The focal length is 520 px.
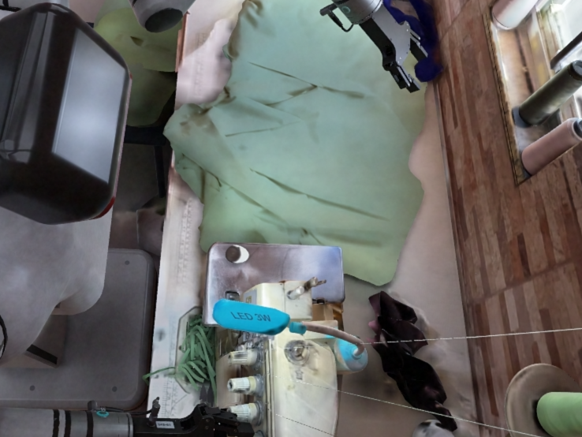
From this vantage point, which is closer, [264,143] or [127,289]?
[264,143]

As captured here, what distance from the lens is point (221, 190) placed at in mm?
912

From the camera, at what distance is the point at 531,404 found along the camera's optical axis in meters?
0.644

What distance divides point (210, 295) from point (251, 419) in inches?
8.09

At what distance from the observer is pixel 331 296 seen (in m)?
0.813

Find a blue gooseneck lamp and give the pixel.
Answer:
(253, 323)

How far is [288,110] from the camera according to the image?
3.339 feet

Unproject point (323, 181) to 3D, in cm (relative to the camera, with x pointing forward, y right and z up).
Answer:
(97.7, 6.0, 7.0)

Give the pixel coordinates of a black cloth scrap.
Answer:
(417,378)

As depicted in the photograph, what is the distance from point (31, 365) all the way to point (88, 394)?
15.6 centimetres

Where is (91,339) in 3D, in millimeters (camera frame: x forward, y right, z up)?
(1235, -481, -293)

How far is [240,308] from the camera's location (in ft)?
1.765

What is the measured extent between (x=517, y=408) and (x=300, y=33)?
79.9 centimetres

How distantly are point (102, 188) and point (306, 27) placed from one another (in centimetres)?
84.4

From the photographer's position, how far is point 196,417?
589mm

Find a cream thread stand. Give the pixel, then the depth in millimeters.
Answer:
[524,427], 633 millimeters

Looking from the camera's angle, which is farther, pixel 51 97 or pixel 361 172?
pixel 361 172

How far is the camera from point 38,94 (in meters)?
0.323

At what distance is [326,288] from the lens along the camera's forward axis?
32.17 inches

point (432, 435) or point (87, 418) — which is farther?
point (432, 435)
